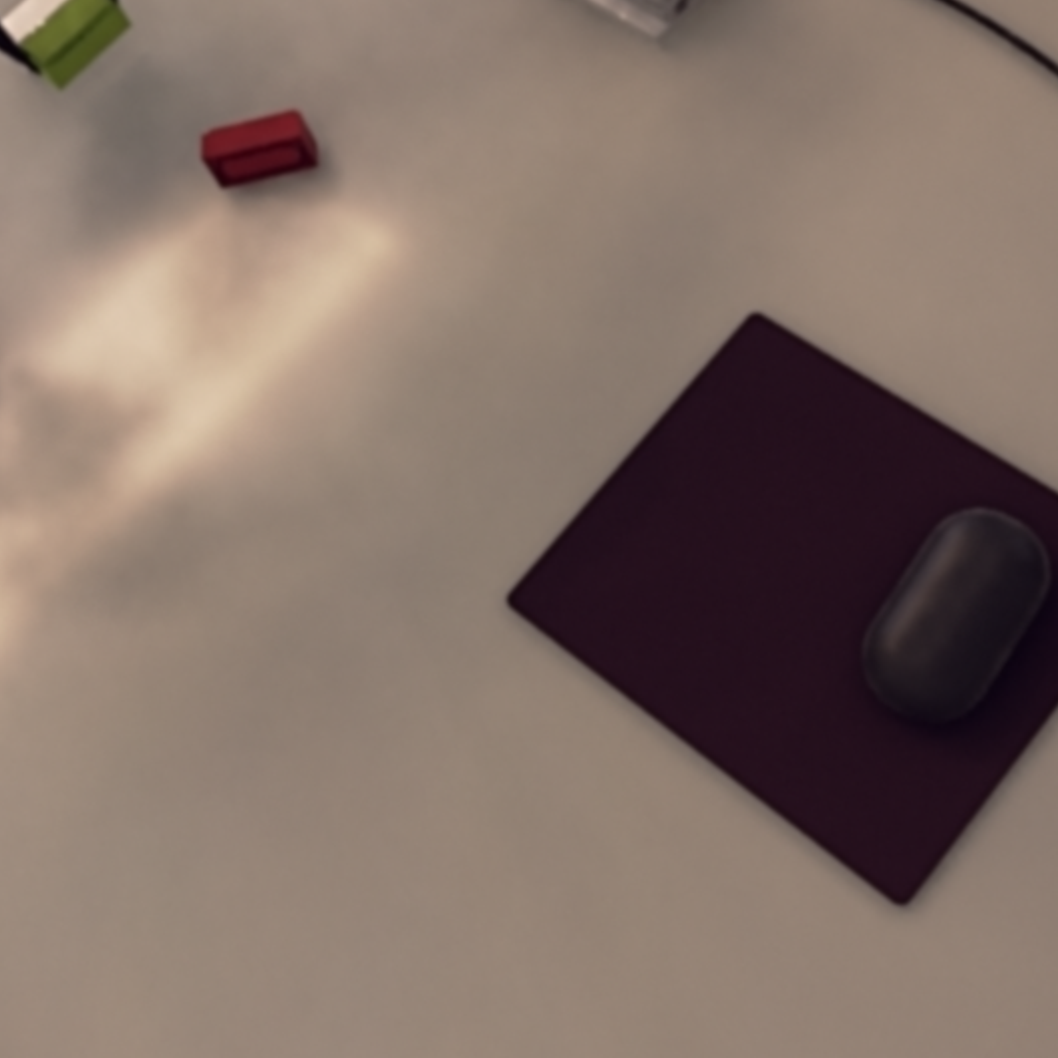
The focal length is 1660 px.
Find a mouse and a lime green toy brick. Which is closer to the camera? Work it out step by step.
Mouse: at (960, 638), depth: about 75.0 cm
Lime green toy brick: at (69, 53), depth: about 103.4 cm
Comparison: 75.0 < 103.4
Closer to the camera: mouse
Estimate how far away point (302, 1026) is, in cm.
77.7
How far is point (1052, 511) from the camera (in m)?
0.804
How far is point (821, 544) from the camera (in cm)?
82.4
